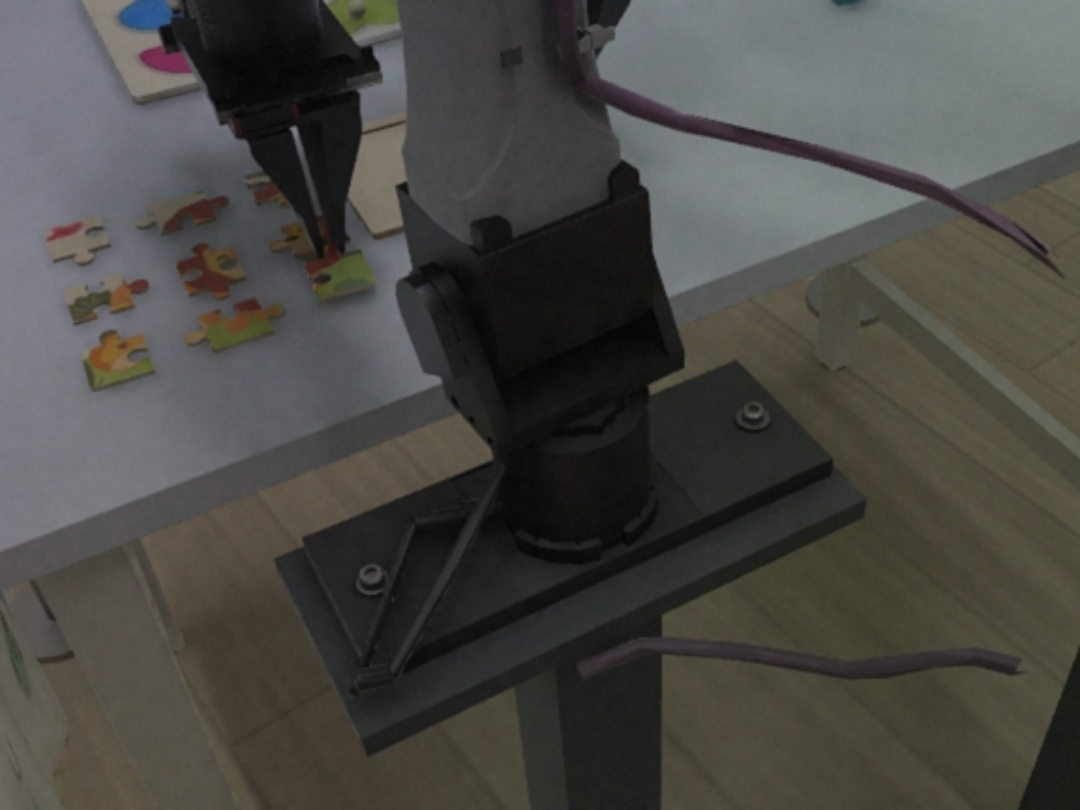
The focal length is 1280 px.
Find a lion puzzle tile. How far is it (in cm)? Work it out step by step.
Pixel: (250, 314)
Endpoints: (183, 342), (284, 308)
Apparent size = sqrt((284 - 183)^2 + (342 - 308)^2) = 107 px
Actual size: about 5.0 cm
Depth = focal length * actual size / apparent size = 1280 * 5.0 / 107 = 59.8 cm
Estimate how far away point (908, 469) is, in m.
1.568
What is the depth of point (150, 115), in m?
0.777
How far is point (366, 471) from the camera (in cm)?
158.2
